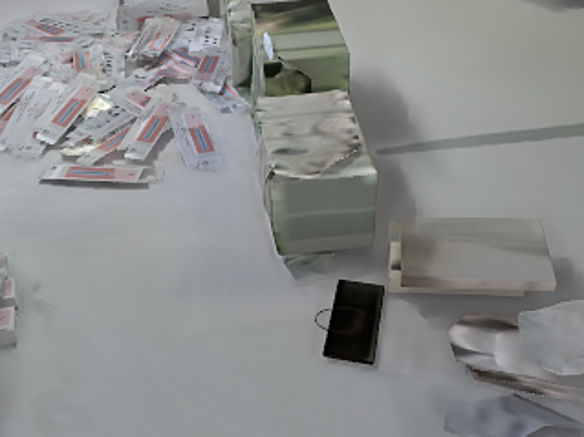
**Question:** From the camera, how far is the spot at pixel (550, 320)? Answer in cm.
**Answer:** Roughly 109 centimetres.

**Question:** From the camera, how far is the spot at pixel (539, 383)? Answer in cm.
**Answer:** Roughly 107 centimetres.

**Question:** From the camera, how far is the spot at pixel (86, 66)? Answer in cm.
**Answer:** Roughly 180 centimetres.

